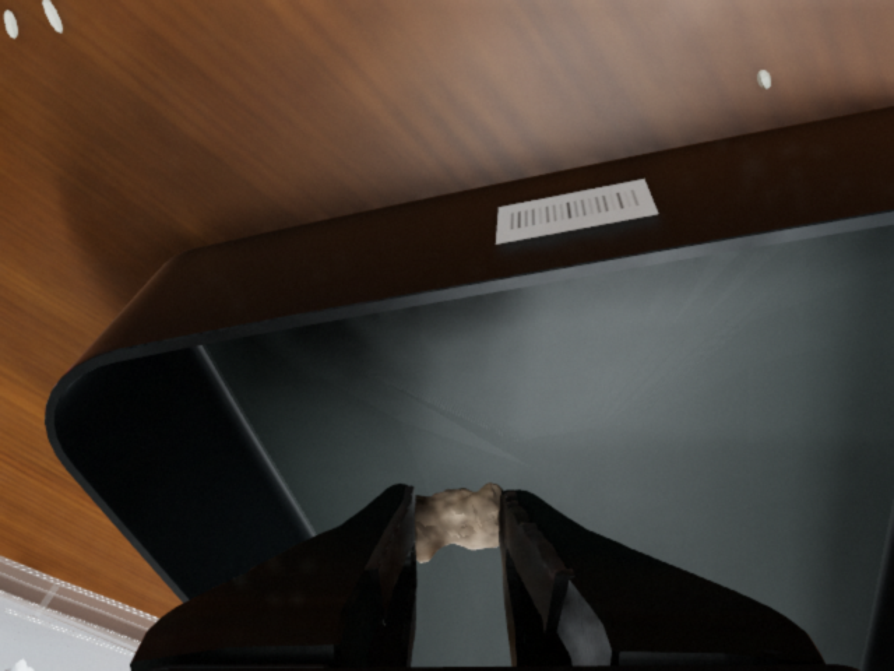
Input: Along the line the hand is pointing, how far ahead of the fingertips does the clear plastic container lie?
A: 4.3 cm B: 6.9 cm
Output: B
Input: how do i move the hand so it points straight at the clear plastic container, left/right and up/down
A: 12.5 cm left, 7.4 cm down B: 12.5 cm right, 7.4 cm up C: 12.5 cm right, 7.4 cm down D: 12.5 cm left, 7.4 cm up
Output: A
